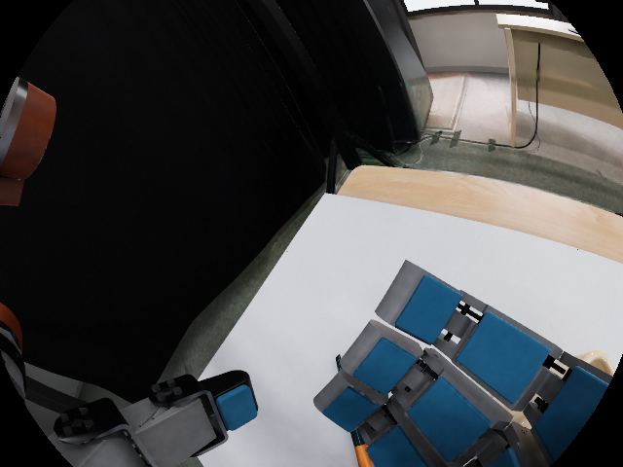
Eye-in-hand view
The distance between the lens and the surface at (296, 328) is 27.3 centimeters.
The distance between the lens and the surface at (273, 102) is 93.9 centimeters.
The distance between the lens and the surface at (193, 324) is 135.8 centimeters.
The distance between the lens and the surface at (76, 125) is 42.4 centimeters.
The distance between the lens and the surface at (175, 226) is 84.0 centimeters.
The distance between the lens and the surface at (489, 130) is 112.1 centimeters.
